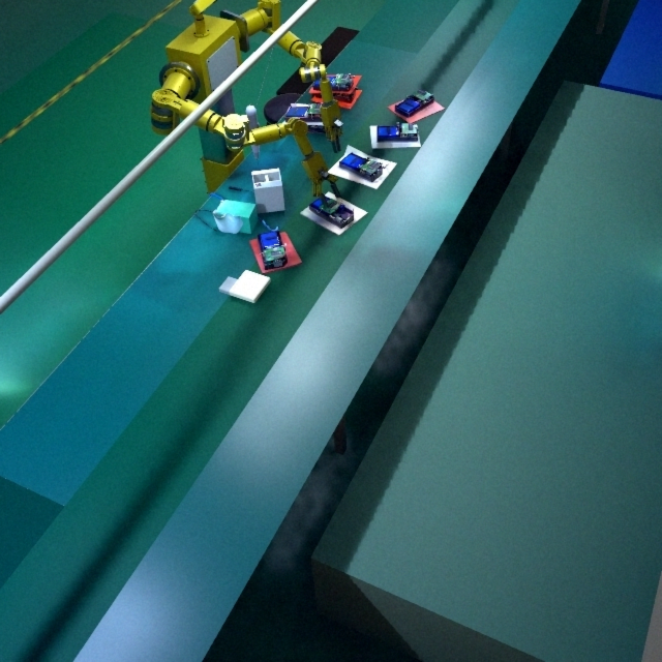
longest extent of the white boxy machine at (268, 189):
0.19 m
required jaw opening for the white boxy machine at (268, 189):
0.12 m
the teal box at (234, 222) width:
0.14 m
the green conveyor belt at (227, 355) distance from lens:
2.99 m
